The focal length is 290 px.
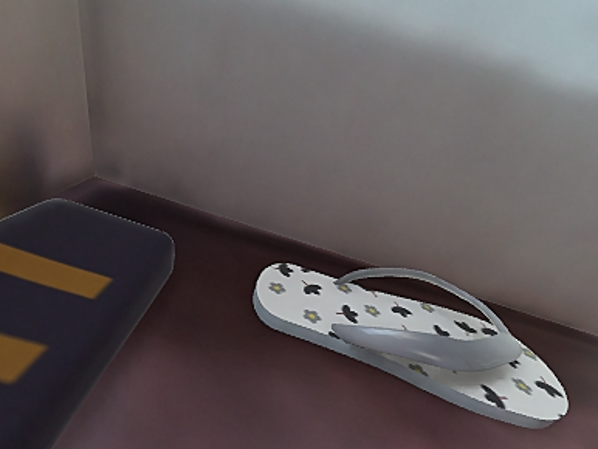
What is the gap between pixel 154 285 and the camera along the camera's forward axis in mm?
163

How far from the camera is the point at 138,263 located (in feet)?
0.501

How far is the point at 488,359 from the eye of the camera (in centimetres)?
17.0

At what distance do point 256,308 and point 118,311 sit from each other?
9.4 cm

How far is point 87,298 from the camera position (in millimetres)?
120

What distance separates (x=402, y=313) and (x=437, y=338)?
65 mm

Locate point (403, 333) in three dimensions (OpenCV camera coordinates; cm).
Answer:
(6.4, 7.2, 17.3)

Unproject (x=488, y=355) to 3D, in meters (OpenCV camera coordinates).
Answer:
(0.115, 0.084, 0.172)

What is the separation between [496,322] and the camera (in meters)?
0.218

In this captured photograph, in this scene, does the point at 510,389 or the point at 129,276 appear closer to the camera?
the point at 129,276

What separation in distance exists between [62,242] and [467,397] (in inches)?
10.02

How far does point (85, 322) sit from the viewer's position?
0.361 ft

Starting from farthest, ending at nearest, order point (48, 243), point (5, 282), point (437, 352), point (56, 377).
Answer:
1. point (437, 352)
2. point (48, 243)
3. point (5, 282)
4. point (56, 377)

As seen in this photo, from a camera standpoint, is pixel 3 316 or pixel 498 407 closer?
pixel 3 316

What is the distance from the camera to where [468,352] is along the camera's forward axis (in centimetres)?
16.8

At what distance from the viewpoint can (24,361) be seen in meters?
0.088
